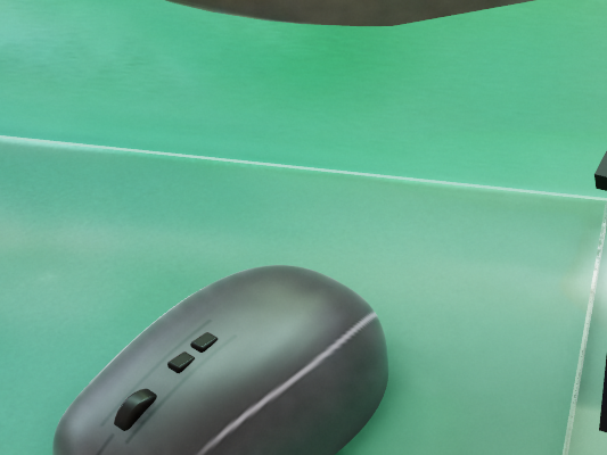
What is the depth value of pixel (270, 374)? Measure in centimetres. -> 56.8cm
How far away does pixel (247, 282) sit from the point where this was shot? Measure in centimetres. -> 59.9cm
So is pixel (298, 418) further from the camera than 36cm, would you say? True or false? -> true
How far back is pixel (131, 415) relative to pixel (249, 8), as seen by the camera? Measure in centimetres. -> 18.3cm
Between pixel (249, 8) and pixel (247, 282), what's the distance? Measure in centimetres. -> 23.0cm
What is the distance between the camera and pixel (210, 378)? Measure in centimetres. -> 56.6cm
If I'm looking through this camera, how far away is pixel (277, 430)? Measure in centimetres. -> 56.5cm
